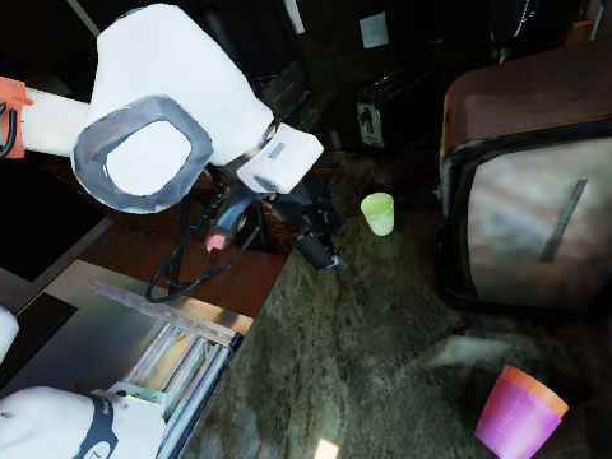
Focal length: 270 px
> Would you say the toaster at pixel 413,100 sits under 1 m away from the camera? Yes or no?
Yes
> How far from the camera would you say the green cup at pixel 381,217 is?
0.608 m
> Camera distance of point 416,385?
0.436 m
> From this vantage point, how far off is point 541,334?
0.410 m
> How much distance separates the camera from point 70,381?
0.798 m
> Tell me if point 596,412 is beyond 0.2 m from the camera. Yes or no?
Yes
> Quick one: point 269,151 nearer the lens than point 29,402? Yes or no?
Yes
